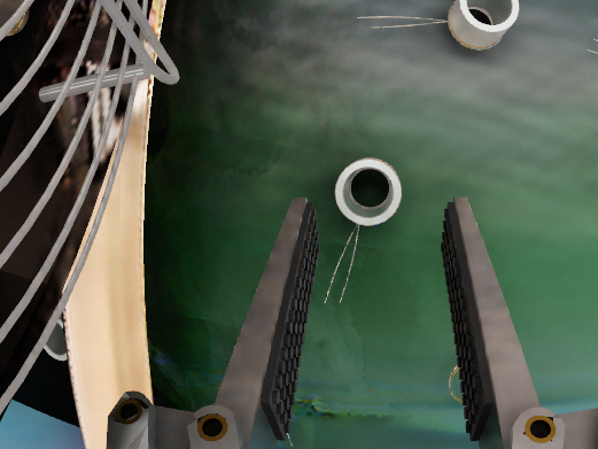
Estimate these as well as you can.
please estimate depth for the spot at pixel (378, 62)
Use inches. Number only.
7.3
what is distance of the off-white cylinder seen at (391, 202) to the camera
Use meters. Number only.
0.161
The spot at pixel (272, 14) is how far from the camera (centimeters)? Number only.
19.0
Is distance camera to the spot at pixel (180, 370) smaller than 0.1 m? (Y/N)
N
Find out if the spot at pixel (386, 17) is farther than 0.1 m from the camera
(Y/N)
Y
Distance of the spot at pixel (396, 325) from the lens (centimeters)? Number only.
19.9
